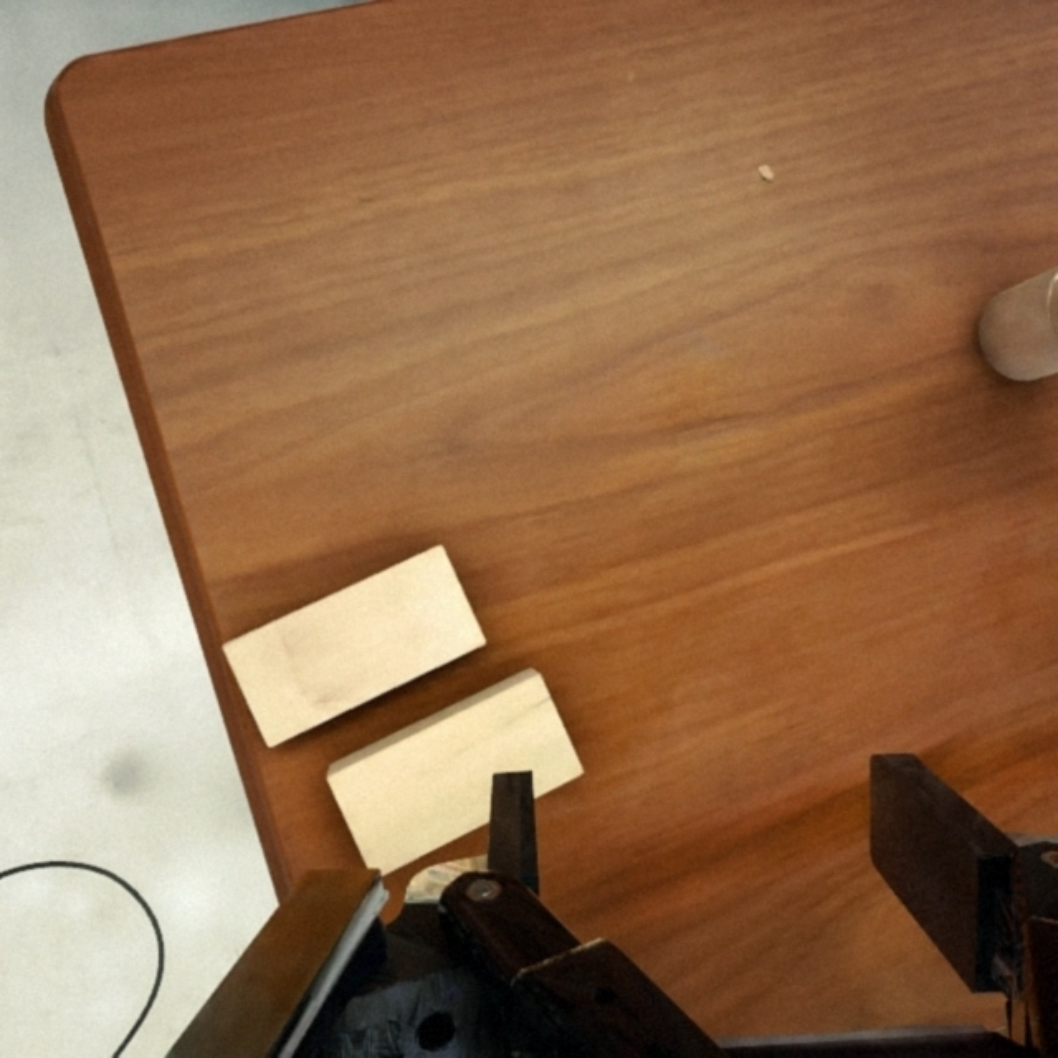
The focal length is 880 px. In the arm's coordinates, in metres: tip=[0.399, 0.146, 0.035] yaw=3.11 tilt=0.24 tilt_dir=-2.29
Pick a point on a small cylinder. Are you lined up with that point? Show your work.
Small cylinder: at (1029, 356)
Spot straight below the gripper: (595, 724)
Gap right in the image ~ 0.130 m
Gap up in the image ~ 0.099 m
Image right, in the arm's axes = (cos(yaw), sin(yaw)) = (cos(3.11), sin(3.11)) = (-1.000, 0.032)
Image up, in the arm's axes = (-sin(yaw), cos(yaw)) = (-0.032, -1.000)
Move = gap right * image right + gap up * image up = 0.130 * (-1.000, 0.032) + 0.099 * (-0.032, -1.000) = (-0.133, -0.095) m
Goal = tip + move = (0.399, 0.146) + (-0.133, -0.095) = (0.266, 0.051) m
Length of the move = sqrt((-0.133)**2 + (-0.095)**2) = 0.163 m
Lined up (within 0.02 m)? 0.163 >= 0.02, so no
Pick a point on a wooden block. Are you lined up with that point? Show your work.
Wooden block: at (379, 789)
Spot straight below the gripper: (595, 724)
Gap right in the image ~ -0.060 m
Gap up in the image ~ -0.009 m
Image right, in the arm's axes = (cos(yaw), sin(yaw)) = (cos(3.11), sin(3.11)) = (-1.000, 0.032)
Image up, in the arm's axes = (-sin(yaw), cos(yaw)) = (-0.032, -1.000)
Move = gap right * image right + gap up * image up = -0.060 * (-1.000, 0.032) + (-0.009) * (-0.032, -1.000) = (0.060, 0.007) m
Goal = tip + move = (0.399, 0.146) + (0.060, 0.007) = (0.459, 0.153) m
Length of the move = sqrt(0.060**2 + 0.007**2) = 0.060 m
Lined up (within 0.02 m)? 0.060 >= 0.02, so no
